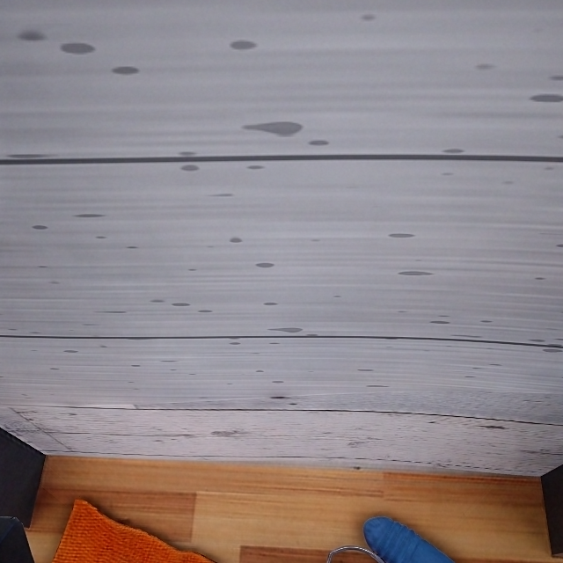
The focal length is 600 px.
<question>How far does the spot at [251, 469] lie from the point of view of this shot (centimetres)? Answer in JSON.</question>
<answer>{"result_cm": 39.5}</answer>
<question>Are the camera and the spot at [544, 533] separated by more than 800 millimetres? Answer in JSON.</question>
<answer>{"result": false}</answer>
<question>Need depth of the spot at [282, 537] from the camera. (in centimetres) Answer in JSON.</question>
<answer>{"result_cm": 37.5}</answer>
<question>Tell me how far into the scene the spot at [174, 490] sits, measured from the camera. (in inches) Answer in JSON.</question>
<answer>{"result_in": 15.4}</answer>
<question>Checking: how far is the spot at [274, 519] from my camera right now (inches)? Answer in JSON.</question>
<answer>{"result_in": 15.0}</answer>
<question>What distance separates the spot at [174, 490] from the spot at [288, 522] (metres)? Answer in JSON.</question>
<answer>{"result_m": 0.076}</answer>
